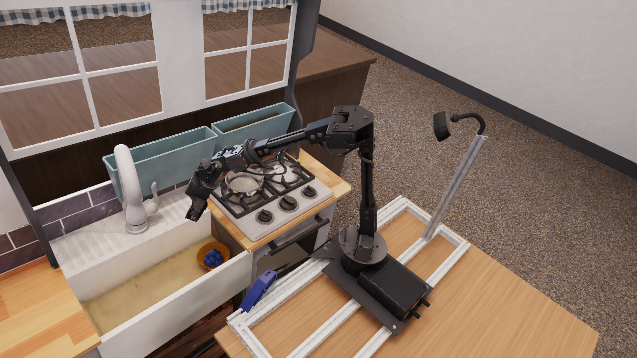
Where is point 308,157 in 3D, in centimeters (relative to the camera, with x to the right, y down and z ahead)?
(-3.1, -6.8, 114.5)

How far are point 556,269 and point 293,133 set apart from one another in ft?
5.449

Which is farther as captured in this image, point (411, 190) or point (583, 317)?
point (411, 190)

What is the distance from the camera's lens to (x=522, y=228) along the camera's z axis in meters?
1.886

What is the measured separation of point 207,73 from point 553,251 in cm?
180.3

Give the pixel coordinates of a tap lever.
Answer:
(152, 205)

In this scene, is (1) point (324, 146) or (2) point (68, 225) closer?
(1) point (324, 146)

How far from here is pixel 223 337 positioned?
671 mm

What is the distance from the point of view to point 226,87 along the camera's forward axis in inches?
43.27

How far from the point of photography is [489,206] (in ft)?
6.508

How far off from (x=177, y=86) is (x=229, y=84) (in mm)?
358

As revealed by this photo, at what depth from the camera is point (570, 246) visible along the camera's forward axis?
1.839 meters

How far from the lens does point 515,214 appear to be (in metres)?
1.969

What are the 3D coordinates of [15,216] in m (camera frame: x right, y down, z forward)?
(-0.550, 0.068, 0.649)

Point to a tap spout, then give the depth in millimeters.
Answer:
[126, 172], 618 millimeters

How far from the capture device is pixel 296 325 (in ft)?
2.339

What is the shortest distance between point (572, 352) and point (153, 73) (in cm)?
130.2

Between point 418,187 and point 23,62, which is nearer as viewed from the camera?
point 23,62

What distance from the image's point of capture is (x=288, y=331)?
2.302ft
